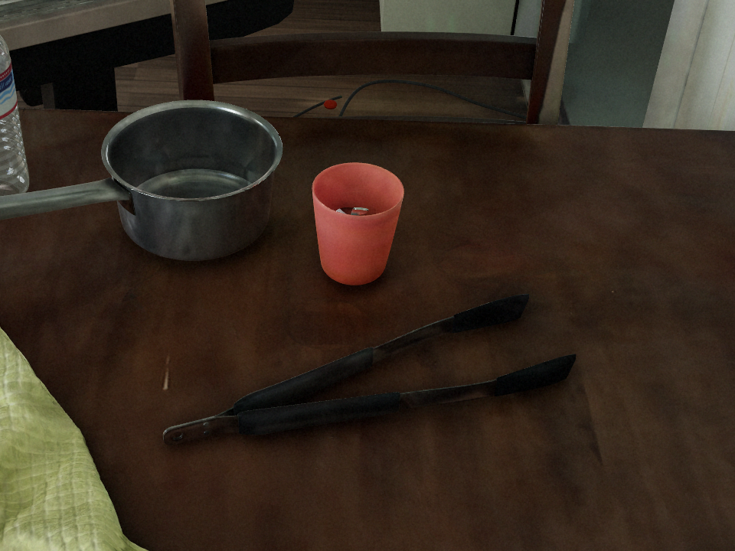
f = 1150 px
How much distance lies between the chair at [300, 60] and the point at [563, 277], point to point, in centimeters? Digits only. Answer: 39
depth from camera for the grey saucepan at [194, 194]
In centimeters, please. Digits only. Answer: 107
How much distance separates the camera from the point at [667, 200], in centimeters? Digits only. Answer: 112
If I'm looking through this camera, how far away is the orange cup at [346, 247], in centimeters? Digits only. Answer: 95
Is the chair at [300, 60] less than 200 cm out from the lens? Answer: Yep
Give me the range from the camera to the point at [574, 242]. In centimeters, please. Digits only. Answer: 106
Need the camera-distance difference: the point at [233, 30] minus the point at [563, 277]. In centimeters, please. Digits only. Answer: 44
